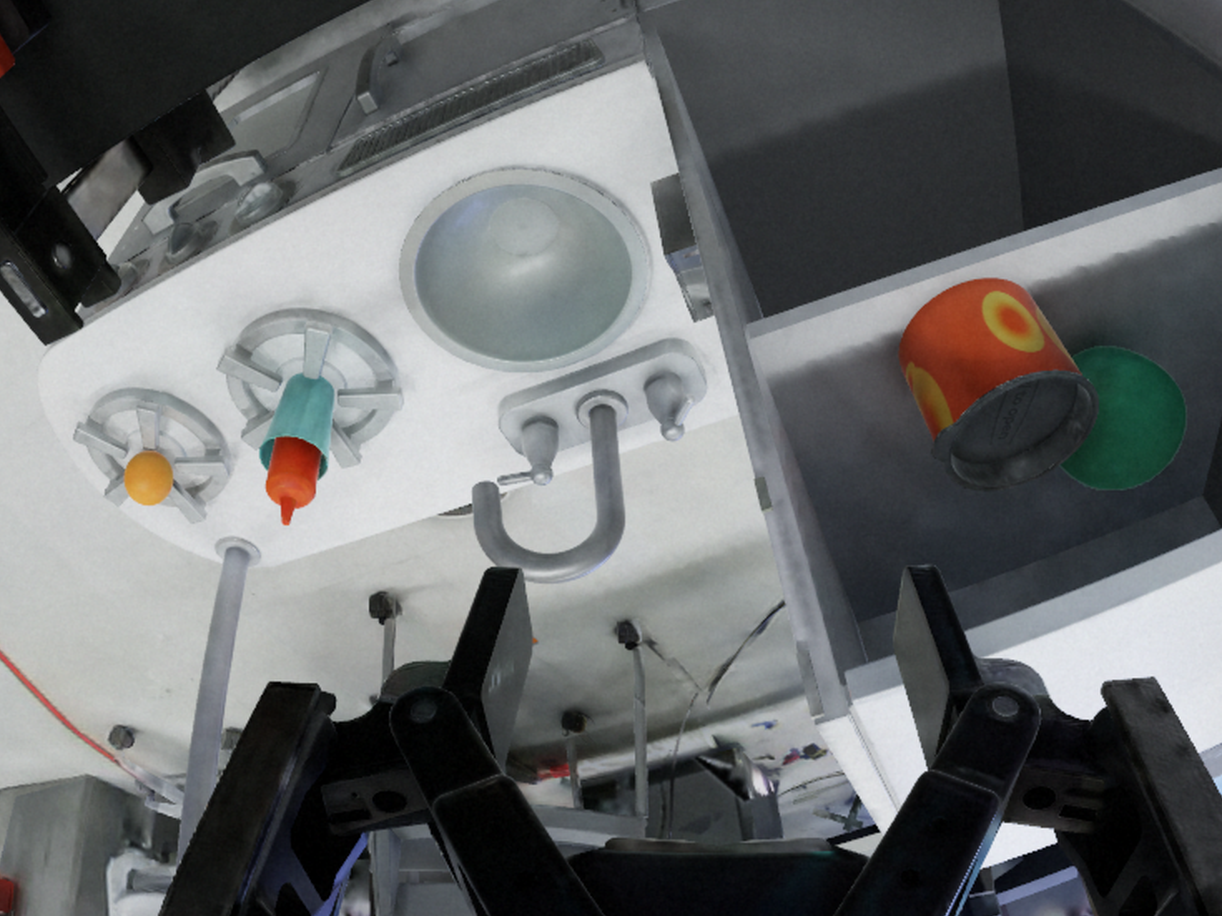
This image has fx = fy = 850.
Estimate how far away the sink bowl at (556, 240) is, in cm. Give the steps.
Actual size ≈ 16.5 cm
Edges: (399, 270), (648, 270)
Apparent size = 648 − 399 = 249 px
Distance = focal length × actual size / apparent size = 850 × 16.5 / 249 = 56.3 cm
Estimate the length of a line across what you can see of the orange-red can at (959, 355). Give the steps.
Actual size ≈ 6.1 cm
Edges: (906, 379), (1045, 318)
Apparent size = √((1045 − 906)² + (379 − 318)²) = 152 px
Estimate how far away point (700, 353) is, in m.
0.621
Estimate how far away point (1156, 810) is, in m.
0.095
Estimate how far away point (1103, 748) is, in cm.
10.9
